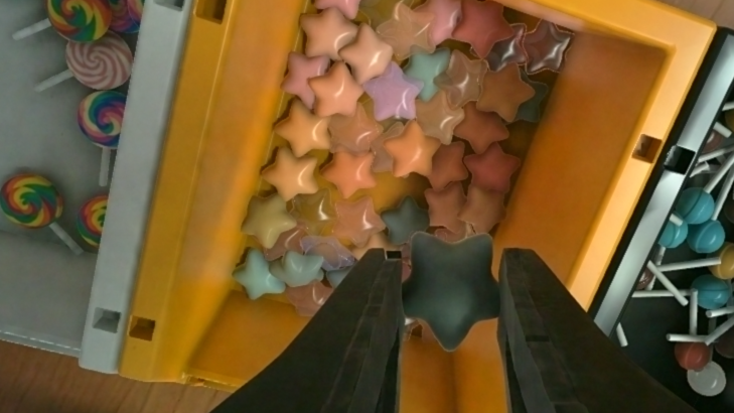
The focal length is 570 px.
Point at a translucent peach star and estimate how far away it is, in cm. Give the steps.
Pixel: (402, 28)
Edges: (375, 31), (431, 31)
Span in pixels = 431 - 375 = 56 px
Physical span ≈ 2.0 cm
Distance = focal length * physical span / span in pixels = 570 * 2.0 / 56 = 20.4 cm
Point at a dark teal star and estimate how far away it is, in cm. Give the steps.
Pixel: (458, 298)
Edges: (451, 243), (451, 351)
Span in pixels = 351 - 243 = 108 px
Physical span ≈ 1.9 cm
Distance = focal length * physical span / span in pixels = 570 * 1.9 / 108 = 10.0 cm
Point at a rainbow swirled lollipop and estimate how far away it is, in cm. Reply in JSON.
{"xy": [69, 17], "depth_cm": 18.8}
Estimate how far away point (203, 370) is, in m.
0.19
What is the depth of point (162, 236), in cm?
14.5
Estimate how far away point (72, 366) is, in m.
0.25
